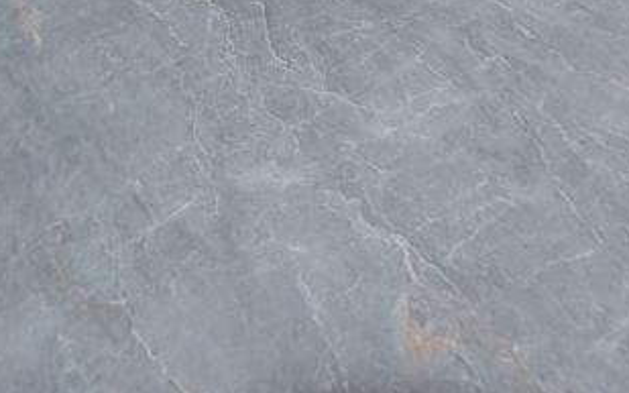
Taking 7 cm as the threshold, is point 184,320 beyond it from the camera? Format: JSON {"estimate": true}
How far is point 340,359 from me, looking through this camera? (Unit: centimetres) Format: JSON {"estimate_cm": 12.9}
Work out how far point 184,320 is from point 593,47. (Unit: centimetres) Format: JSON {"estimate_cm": 19.4}
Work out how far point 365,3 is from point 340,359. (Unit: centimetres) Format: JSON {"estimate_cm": 17.8}
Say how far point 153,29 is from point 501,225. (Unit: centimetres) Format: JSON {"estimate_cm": 18.5}
